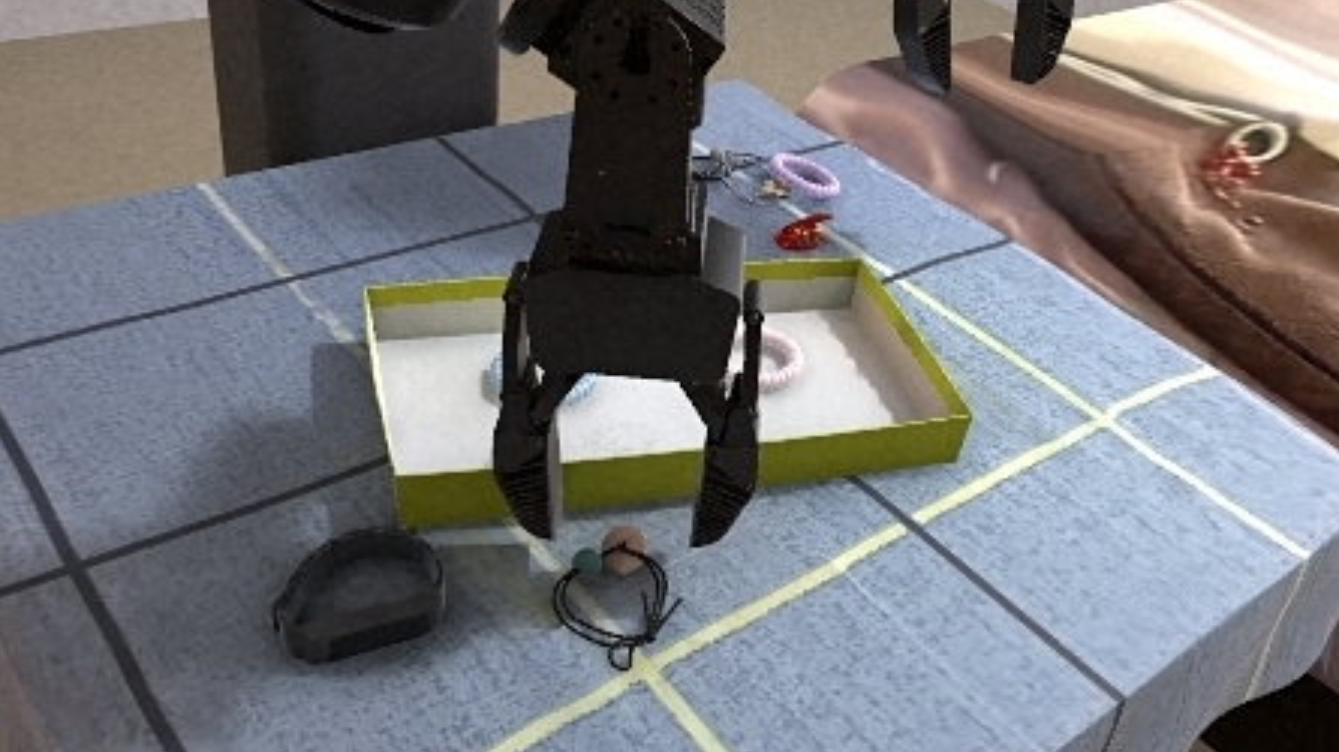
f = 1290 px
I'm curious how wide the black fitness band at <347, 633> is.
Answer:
about 68 millimetres
